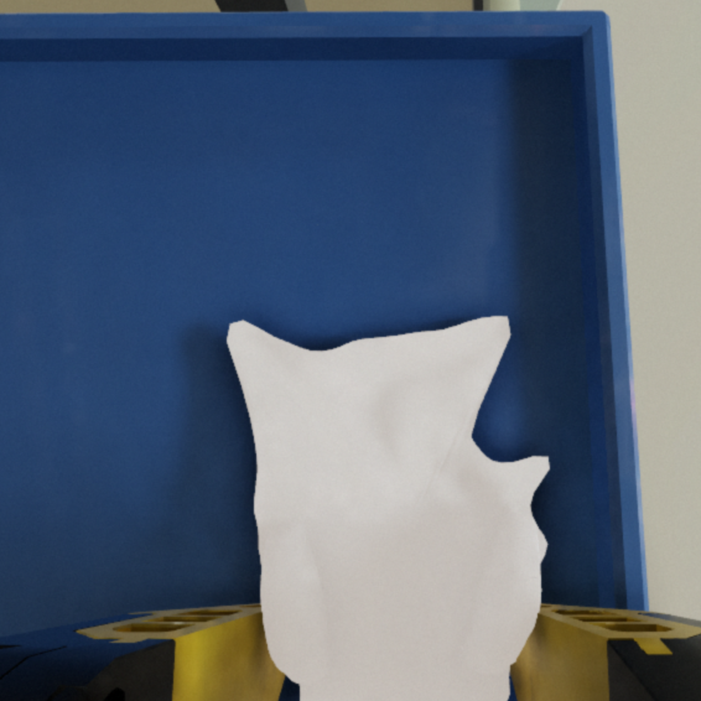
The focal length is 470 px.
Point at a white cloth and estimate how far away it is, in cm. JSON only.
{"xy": [364, 460], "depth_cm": 11.6}
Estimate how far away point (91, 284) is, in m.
0.133
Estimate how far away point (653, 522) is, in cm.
59.7
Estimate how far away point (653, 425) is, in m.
0.596
